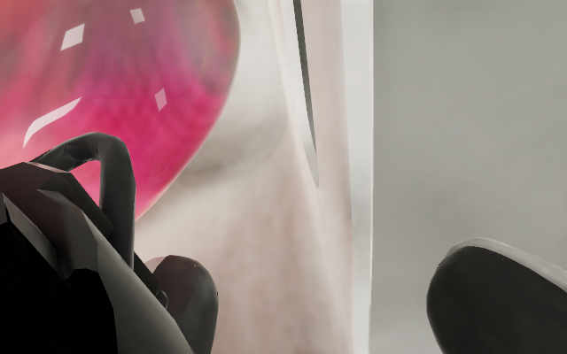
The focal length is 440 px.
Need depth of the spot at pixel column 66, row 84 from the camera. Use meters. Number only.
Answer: 0.081
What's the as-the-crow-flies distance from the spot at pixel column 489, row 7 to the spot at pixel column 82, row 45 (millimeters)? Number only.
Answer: 119
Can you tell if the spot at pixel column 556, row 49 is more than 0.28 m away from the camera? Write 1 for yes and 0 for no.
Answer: 0
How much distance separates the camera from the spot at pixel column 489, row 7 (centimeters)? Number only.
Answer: 13.8
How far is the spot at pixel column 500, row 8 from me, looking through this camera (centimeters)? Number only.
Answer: 13.8
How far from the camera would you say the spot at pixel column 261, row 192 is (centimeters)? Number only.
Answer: 15.9
